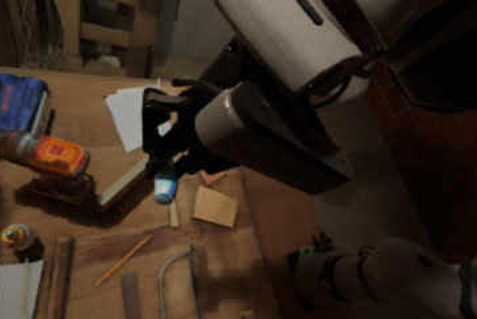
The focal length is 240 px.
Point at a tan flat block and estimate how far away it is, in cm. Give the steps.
Location: (205, 200)
Edge pixels: (194, 201), (236, 213)
Apparent span = sqrt((236 - 194)^2 + (213 - 201)^2) = 44 px
Real span: about 13.2 cm
Distance = focal length * real span / apparent span = 240 * 13.2 / 44 = 72.0 cm
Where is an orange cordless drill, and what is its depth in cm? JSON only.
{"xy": [57, 162], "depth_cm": 38.8}
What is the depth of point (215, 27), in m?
1.772
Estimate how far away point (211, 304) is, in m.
0.630
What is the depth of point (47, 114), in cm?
60.1
